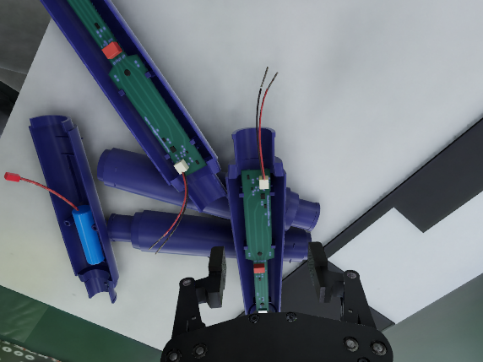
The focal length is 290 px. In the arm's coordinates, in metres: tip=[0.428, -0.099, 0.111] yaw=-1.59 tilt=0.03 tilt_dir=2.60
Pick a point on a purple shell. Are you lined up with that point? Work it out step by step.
Purple shell: pixel (190, 159)
Where the gripper would land: (264, 224)
Error right in the picture ≈ -0.048 m
Error up in the picture ≈ 0.050 m
Picture right, in the arm's axes = (cos(yaw), sin(yaw)) = (cos(-1.59), sin(-1.59)) = (-0.019, -1.000)
Picture up, in the arm's axes = (-sin(yaw), cos(yaw)) = (1.000, -0.019)
Move = error right × picture right + error up × picture up = -0.048 × (-0.019, -1.000) + 0.050 × (1.000, -0.019) = (0.051, 0.047) m
Target = tip + move = (0.428, -0.099) + (0.051, 0.047) = (0.479, -0.052) m
Length of the move = √(0.051² + 0.047²) = 0.069 m
Lined up (within 0.02 m)? 0.069 ≥ 0.02, so no
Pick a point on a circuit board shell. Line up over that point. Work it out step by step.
Circuit board shell: pixel (263, 200)
Where the gripper would land: (264, 224)
Error right in the picture ≈ -0.001 m
Error up in the picture ≈ 0.021 m
Picture right, in the arm's axes = (cos(yaw), sin(yaw)) = (cos(-1.59), sin(-1.59)) = (-0.019, -1.000)
Picture up, in the arm's axes = (-sin(yaw), cos(yaw)) = (1.000, -0.019)
Move = error right × picture right + error up × picture up = -0.001 × (-0.019, -1.000) + 0.021 × (1.000, -0.019) = (0.021, 0.001) m
Target = tip + move = (0.428, -0.099) + (0.021, 0.001) = (0.449, -0.098) m
Length of the move = √(0.021² + 0.001²) = 0.021 m
Lined up before moving (within 0.02 m)? 0.021 ≥ 0.02, so no
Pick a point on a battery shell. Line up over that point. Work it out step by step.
Battery shell: pixel (101, 267)
Where the gripper would land: (264, 224)
Error right in the picture ≈ -0.149 m
Error up in the picture ≈ -0.059 m
Picture right, in the arm's axes = (cos(yaw), sin(yaw)) = (cos(-1.59), sin(-1.59)) = (-0.019, -1.000)
Picture up, in the arm's axes = (-sin(yaw), cos(yaw)) = (1.000, -0.019)
Move = error right × picture right + error up × picture up = -0.149 × (-0.019, -1.000) + (-0.059) × (1.000, -0.019) = (-0.056, 0.150) m
Target = tip + move = (0.428, -0.099) + (-0.056, 0.150) = (0.372, 0.051) m
Length of the move = √((-0.056)² + 0.150²) = 0.160 m
Lined up before moving (within 0.02 m)? 0.160 ≥ 0.02, so no
